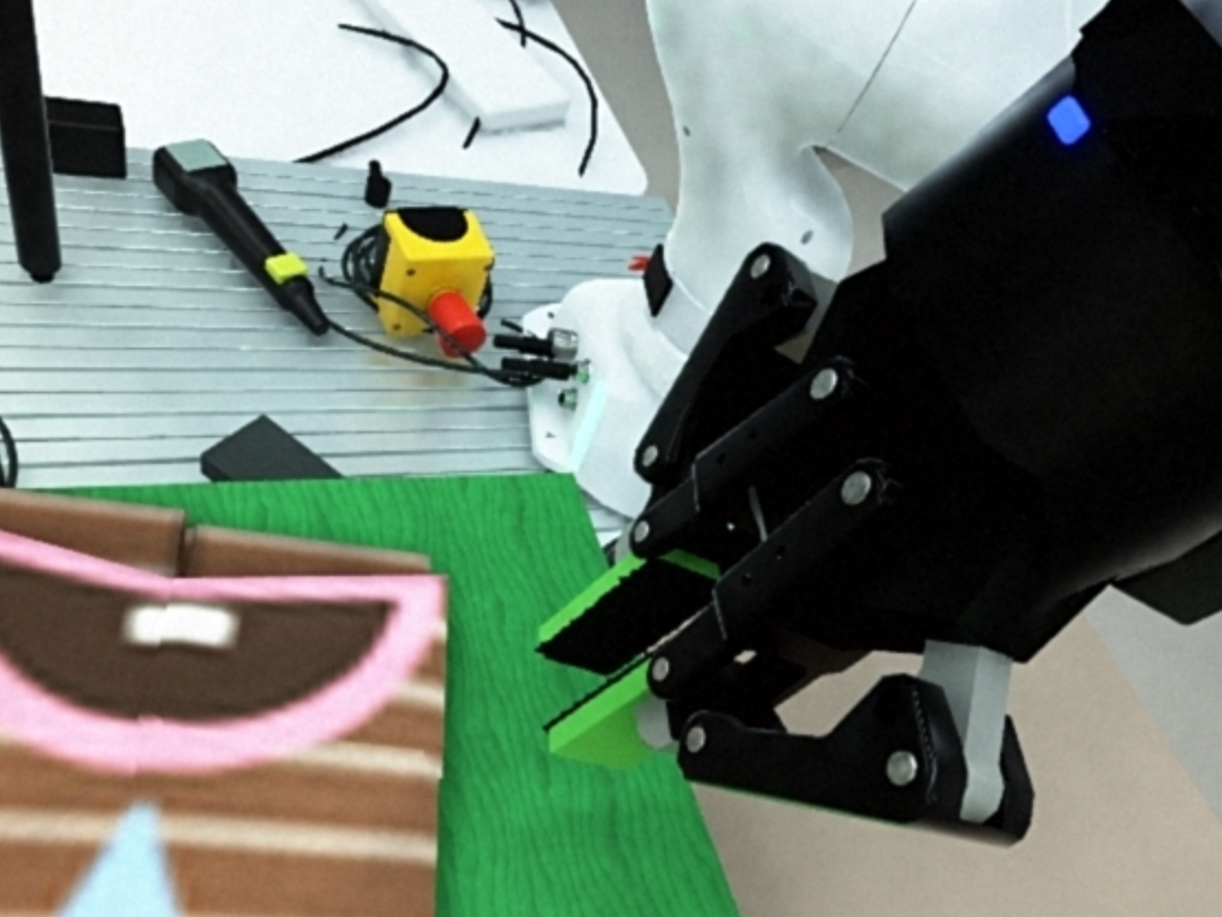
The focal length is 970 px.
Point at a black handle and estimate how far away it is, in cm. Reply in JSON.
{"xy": [198, 174], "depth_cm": 72.3}
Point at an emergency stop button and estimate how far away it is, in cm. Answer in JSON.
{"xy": [449, 275], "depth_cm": 72.2}
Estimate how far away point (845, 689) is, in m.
0.534
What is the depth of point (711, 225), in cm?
55.6
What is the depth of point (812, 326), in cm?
20.5
